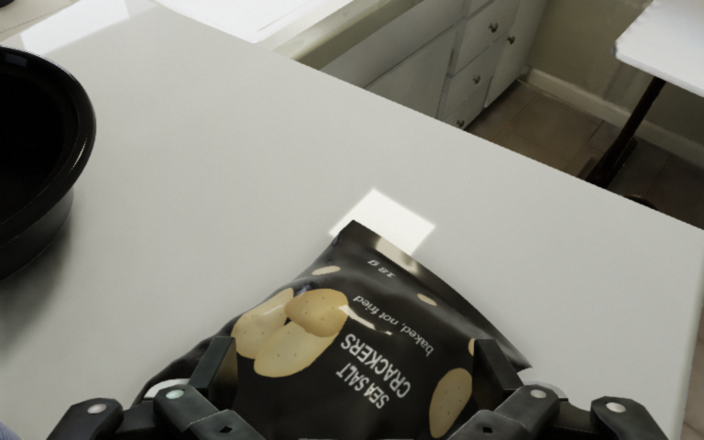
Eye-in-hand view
Which horizontal and vertical shift centers the end effector on the spot at pixel <96, 379>?
(A) 0.124 meters to the right; 0.038 meters up
(B) 0.124 meters to the left; 0.038 meters up
(C) 0.124 meters to the right; 0.038 meters down
(D) 0.124 meters to the left; 0.038 meters down
=> D
In the gripper's camera frame: up or down to point at the spot at pixel <245, 395>?
(A) down
(B) up
=> A
Based on this wrist cam shot, is the spot at pixel <245, 395> left of where the TCP is now?
(A) No
(B) Yes
=> B
How much more forward travel do the fingers need to be level with the spot at pixel <96, 379>?
(A) 0.026 meters
(B) 0.080 meters
(C) 0.046 meters
=> C
How far in front of the tool tip does the spot at pixel <245, 395> sit along the tool axis, ignoring sideways offset?
=> 0.007 meters.
Need the left-right offset of the spot at pixel <322, 333> wrt the fingertips.
=> 0.014 meters to the left.
